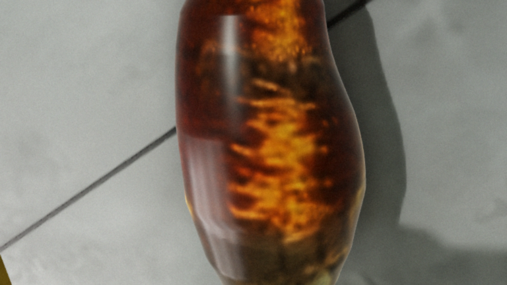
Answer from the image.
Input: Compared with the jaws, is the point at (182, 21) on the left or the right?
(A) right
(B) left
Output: B
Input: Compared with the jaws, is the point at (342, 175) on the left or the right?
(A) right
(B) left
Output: A
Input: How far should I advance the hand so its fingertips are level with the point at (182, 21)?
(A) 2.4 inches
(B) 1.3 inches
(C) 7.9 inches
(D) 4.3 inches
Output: B
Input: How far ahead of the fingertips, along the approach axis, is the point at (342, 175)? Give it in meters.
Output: 0.019 meters.
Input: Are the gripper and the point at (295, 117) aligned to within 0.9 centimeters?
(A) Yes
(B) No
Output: B
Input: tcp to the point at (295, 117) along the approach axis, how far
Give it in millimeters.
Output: 19 millimeters.
